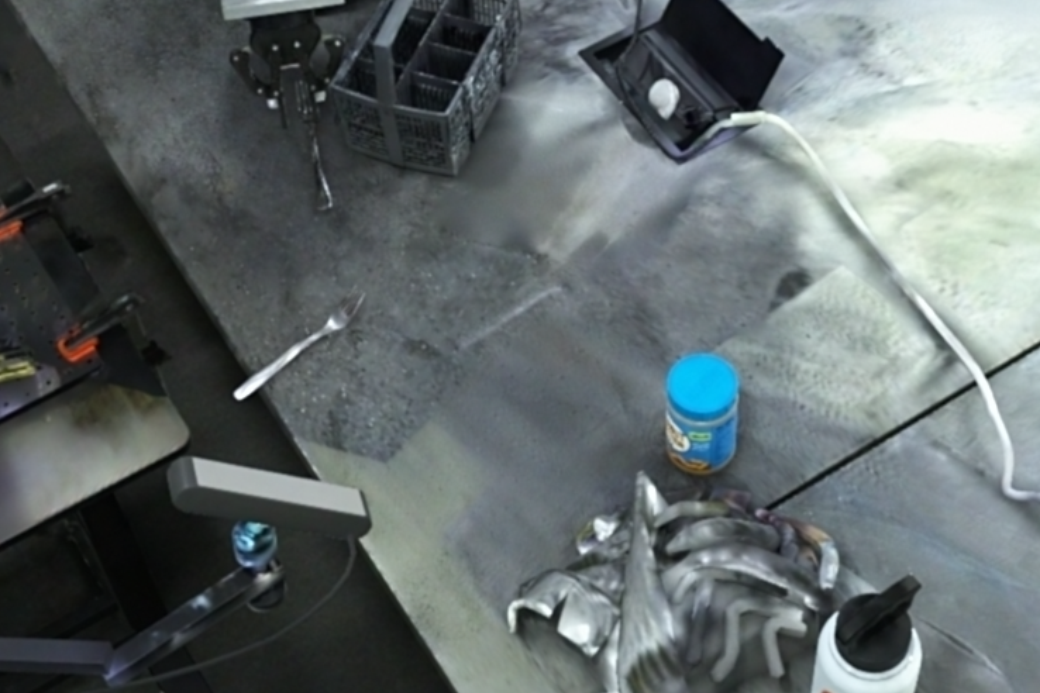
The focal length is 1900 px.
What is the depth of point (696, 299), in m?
2.158
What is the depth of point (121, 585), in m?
2.724
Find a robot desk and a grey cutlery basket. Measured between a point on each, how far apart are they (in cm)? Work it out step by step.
Robot desk: at (48, 399), depth ≈ 215.6 cm
Grey cutlery basket: at (469, 58), depth ≈ 225.5 cm
Offset in the image plane ≈ 61.4 cm
Depth offset = 225.5 - 215.6 = 9.9 cm
Total distance = √(offset in the image plane² + depth offset²) = √(61.4² + 9.9²) = 62.2 cm
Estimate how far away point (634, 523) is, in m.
1.860
